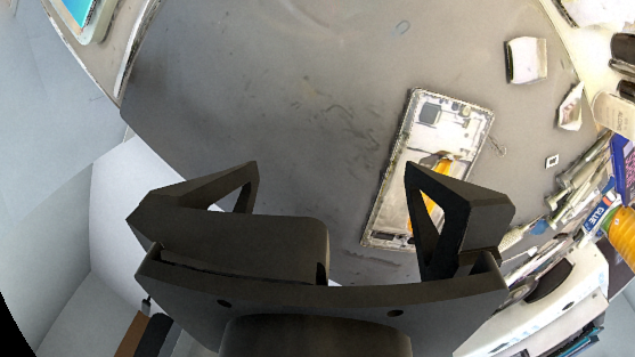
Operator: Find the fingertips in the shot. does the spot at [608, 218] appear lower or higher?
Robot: lower
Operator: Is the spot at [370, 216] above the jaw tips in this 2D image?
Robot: nope
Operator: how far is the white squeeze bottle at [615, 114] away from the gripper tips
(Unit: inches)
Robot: 10.8 in
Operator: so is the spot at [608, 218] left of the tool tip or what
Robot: nope
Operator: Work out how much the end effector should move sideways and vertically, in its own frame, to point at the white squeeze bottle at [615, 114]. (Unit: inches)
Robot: right 10.6 in, up 1.5 in
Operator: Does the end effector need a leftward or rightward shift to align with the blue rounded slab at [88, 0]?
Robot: left
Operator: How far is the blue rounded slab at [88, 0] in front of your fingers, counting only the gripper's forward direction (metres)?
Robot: 0.038 m
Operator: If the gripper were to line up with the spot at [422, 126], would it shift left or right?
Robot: right
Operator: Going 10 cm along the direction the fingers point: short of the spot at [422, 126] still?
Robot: nope
